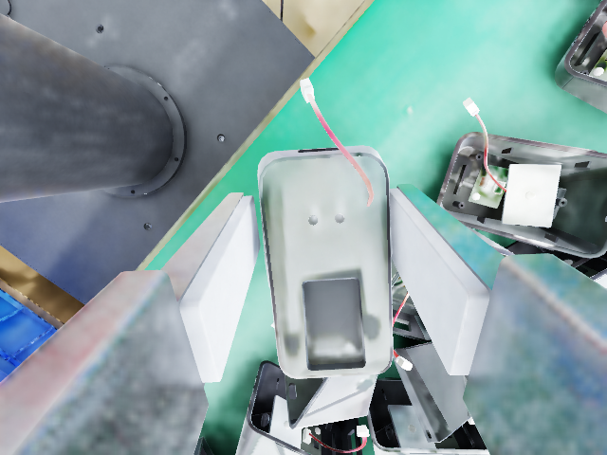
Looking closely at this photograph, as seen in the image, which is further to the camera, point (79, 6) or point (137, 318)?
point (79, 6)

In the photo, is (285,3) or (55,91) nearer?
(55,91)

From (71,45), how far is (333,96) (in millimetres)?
508

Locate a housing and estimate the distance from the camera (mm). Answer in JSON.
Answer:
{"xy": [304, 237], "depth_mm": 79}

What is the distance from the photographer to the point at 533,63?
0.459ft

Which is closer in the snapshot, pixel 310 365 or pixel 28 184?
pixel 310 365

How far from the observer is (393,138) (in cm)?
14.6

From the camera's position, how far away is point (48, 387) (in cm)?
2.4

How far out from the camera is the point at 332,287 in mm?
79

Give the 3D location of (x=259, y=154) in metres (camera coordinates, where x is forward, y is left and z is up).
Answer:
(0.146, 0.022, 0.036)

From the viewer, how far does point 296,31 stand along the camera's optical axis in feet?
2.623

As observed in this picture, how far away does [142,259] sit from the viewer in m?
0.507

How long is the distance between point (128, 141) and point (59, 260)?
315 millimetres

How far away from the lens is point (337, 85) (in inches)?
5.50

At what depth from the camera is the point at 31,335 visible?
52.2 cm

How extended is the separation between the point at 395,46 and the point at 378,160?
90mm

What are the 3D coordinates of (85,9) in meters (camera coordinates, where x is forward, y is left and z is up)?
(0.425, 0.316, 0.318)

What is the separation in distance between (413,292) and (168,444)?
52 mm
